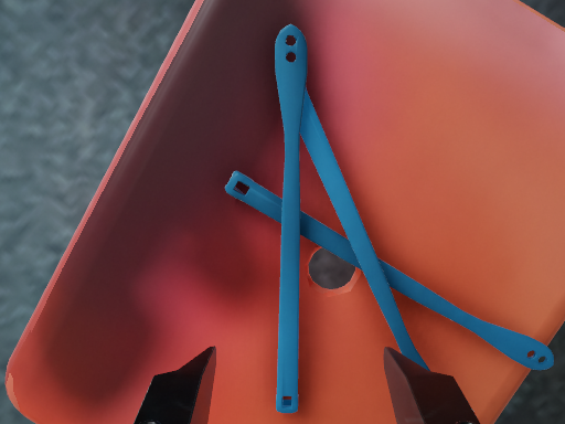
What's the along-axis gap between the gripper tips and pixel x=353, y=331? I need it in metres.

Approximately 0.037 metres.

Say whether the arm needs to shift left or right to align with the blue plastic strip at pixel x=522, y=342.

The answer is right.

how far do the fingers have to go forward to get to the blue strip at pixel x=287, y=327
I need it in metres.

0.029 metres from the fingertips.

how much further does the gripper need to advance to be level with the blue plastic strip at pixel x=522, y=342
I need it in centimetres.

About 3.4 centimetres, forward only.

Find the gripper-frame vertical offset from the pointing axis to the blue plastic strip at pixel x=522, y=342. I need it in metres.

The gripper should go 0.012 metres down.

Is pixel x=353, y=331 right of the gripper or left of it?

For pixel x=353, y=331, it's right.

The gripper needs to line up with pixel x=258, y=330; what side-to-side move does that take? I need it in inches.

Roughly 0.6 inches left for pixel x=258, y=330.

